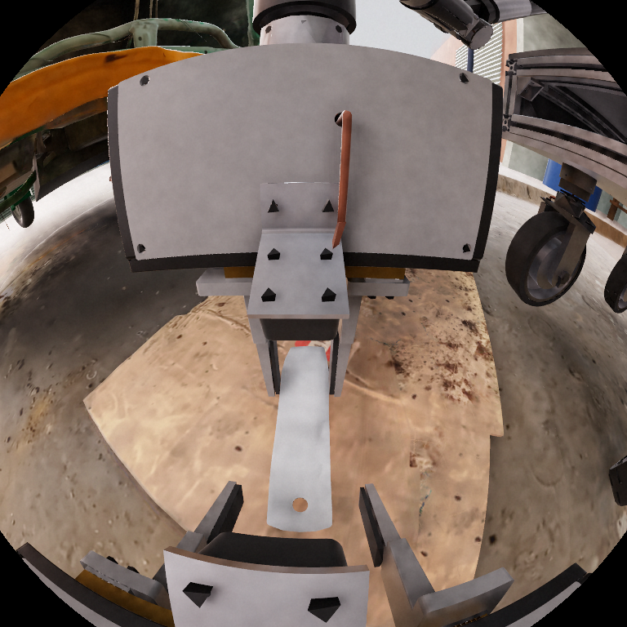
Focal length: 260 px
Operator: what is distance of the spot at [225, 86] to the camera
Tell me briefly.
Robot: That's 60 mm.
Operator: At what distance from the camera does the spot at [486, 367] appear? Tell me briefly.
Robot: 235 mm.
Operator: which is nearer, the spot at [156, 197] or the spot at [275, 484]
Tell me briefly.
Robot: I'd say the spot at [156, 197].
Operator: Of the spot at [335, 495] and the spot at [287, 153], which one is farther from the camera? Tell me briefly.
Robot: I'd go with the spot at [335, 495].
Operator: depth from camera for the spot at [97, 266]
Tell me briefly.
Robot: Looks like 426 mm.
